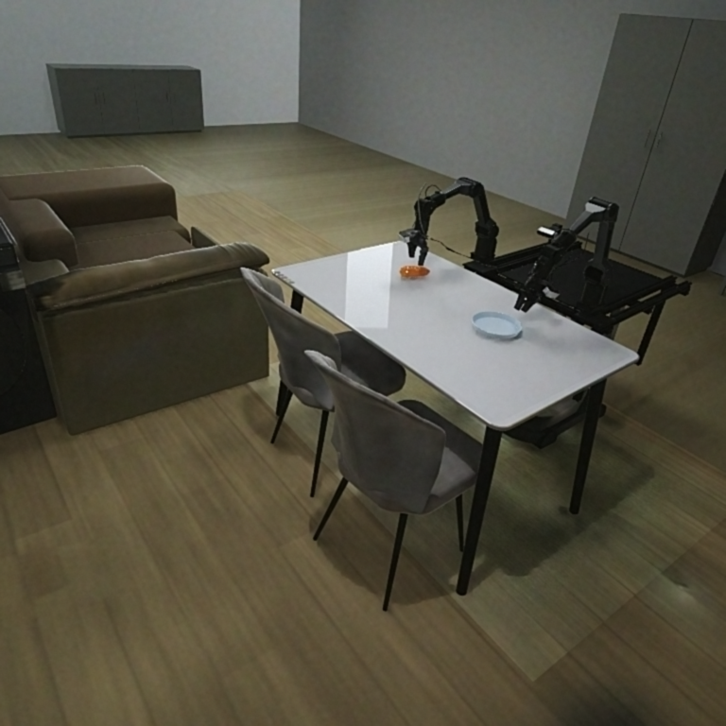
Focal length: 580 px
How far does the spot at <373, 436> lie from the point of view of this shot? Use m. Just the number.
1.60
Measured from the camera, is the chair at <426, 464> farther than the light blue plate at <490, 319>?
no
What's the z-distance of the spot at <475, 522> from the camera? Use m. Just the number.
1.87
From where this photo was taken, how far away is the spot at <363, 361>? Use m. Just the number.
2.32
